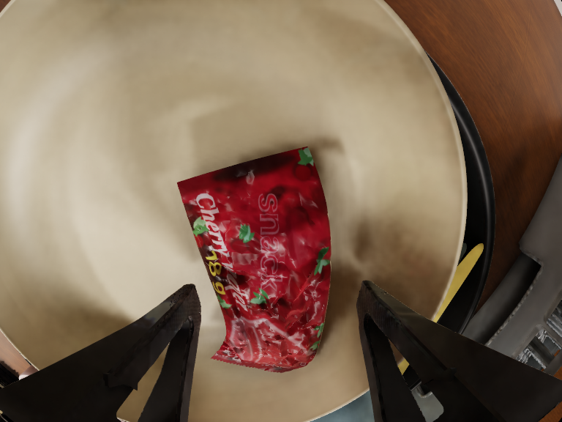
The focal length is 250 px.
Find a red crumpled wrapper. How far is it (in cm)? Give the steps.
Pixel: (288, 276)
Edge pixels: (208, 276), (331, 252)
Size in the image = sqrt((331 - 208)**2 + (276 - 252)**2) = 125 px
True size ~ 4.6 cm
Distance = focal length * true size / size in the image = 250 * 4.6 / 125 = 9.2 cm
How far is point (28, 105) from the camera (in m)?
0.06
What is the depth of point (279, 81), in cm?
7.9
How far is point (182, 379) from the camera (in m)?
0.07
